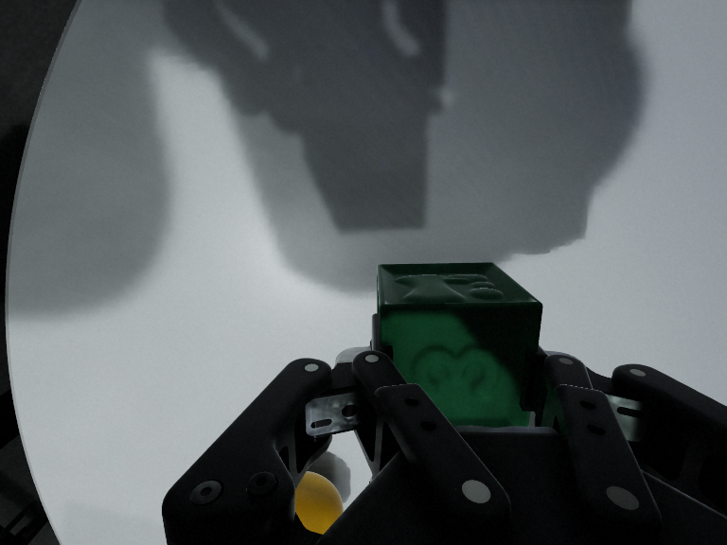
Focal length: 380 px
Can you tell how far the point at column 476, row 212 is from the camera?
A: 243 mm
B: 878 mm
C: 462 mm

A

Distance of the point at column 598, row 136 from the lens?
A: 232 mm
B: 344 mm

A

Quick one: depth of the point at column 392, row 166?
A: 234 mm
B: 455 mm
C: 882 mm

A

Distance of the point at column 463, row 241 from the lens?
A: 248 mm
B: 139 mm

A

Quick check: how far is the point at column 392, row 166 from the point at column 476, row 212?
A: 93 mm
B: 142 mm
C: 40 mm
D: 61 mm

D

How far off is the point at column 19, row 524 from whoever took this picture?
A: 1797 mm
B: 2624 mm
C: 3834 mm
D: 1230 mm

D

